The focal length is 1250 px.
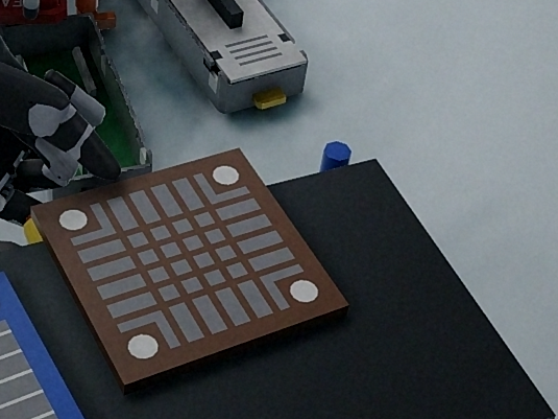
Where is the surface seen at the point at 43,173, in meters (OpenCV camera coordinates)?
(-0.125, -0.019, 0.663)

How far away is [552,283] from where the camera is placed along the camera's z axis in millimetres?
805

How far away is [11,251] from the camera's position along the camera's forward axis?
60.7 cm

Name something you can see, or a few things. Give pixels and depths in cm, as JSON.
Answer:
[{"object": "cover", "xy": [226, 30], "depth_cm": 89.2}, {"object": "brown square plate", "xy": [204, 279], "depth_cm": 59.9}]

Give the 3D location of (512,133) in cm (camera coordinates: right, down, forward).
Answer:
(16.8, -5.5, 90.2)

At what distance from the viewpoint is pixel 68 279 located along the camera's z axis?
59.0cm

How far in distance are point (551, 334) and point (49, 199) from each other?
12.74 inches

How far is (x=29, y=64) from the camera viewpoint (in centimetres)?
88.6

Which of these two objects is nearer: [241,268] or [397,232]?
[241,268]

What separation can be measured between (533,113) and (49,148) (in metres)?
0.41

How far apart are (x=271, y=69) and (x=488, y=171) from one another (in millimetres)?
167

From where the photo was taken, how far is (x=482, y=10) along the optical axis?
1.00 metres

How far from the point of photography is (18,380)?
21.54 inches

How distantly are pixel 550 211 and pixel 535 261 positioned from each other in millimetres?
50

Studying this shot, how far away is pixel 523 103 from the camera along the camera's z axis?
926mm

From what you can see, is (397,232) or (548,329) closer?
(397,232)

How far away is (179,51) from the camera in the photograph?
0.91 m

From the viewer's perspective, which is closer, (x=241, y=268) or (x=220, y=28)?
(x=241, y=268)
